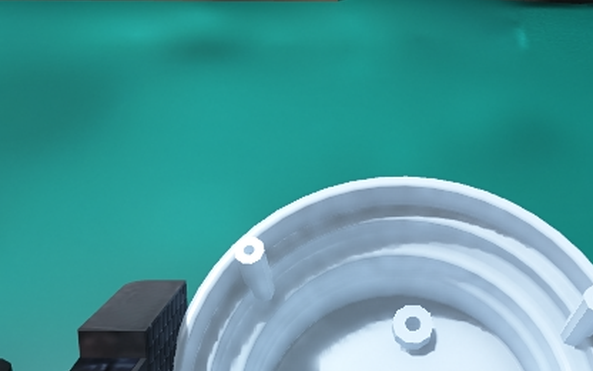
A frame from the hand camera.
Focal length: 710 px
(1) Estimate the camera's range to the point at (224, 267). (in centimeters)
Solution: ~9.6 centimeters.
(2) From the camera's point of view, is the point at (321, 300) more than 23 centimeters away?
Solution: No.
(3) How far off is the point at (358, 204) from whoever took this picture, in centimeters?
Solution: ~10.4 centimeters.
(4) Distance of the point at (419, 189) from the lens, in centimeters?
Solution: ~10.0 centimeters.
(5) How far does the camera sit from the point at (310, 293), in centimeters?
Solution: ~10.8 centimeters.
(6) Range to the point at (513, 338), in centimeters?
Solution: ~10.6 centimeters.
